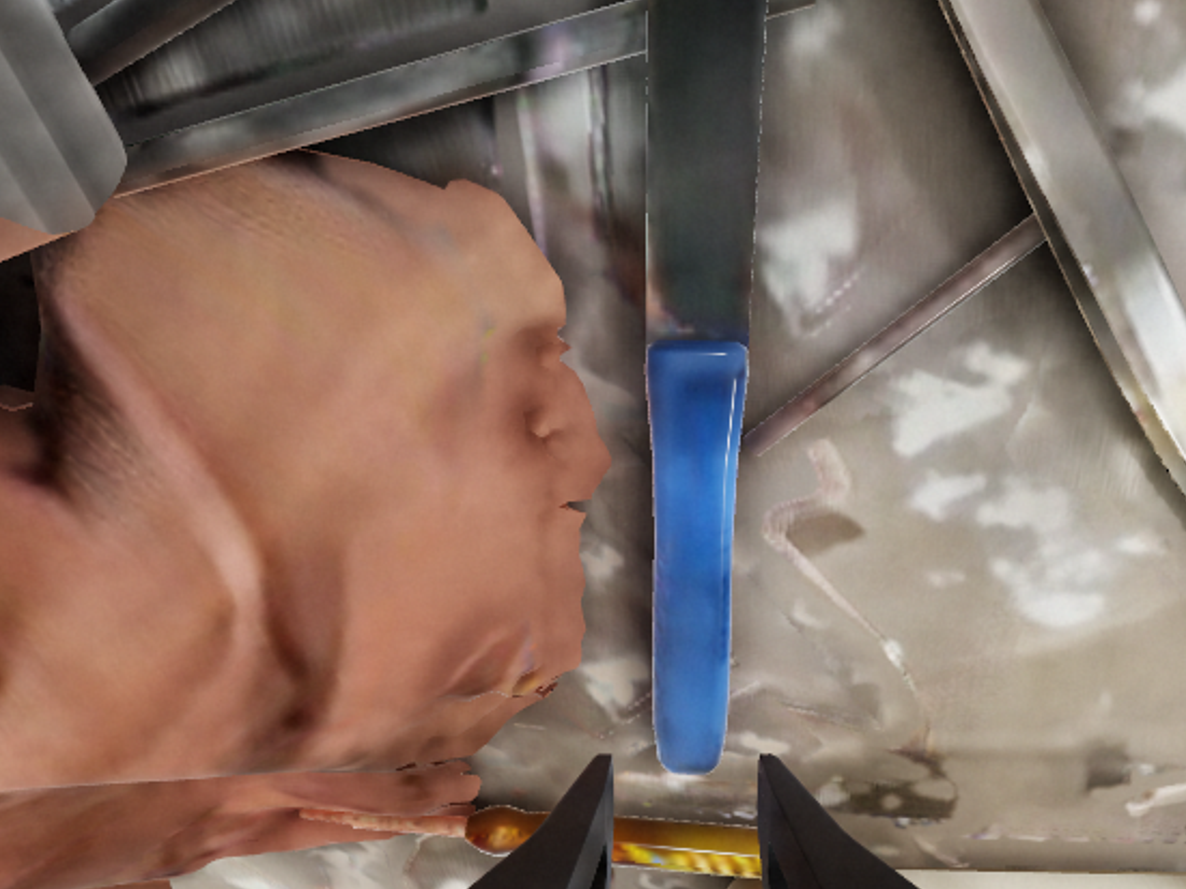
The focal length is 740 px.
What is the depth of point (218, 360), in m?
0.11
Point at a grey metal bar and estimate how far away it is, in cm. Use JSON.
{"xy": [496, 69], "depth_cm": 10.2}
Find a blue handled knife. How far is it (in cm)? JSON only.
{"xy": [711, 235], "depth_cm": 11.0}
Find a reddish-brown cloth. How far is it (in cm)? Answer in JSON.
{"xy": [315, 390], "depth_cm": 11.0}
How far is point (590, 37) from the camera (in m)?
0.10
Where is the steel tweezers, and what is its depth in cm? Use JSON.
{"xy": [1126, 302], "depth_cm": 10.9}
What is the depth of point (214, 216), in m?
0.12
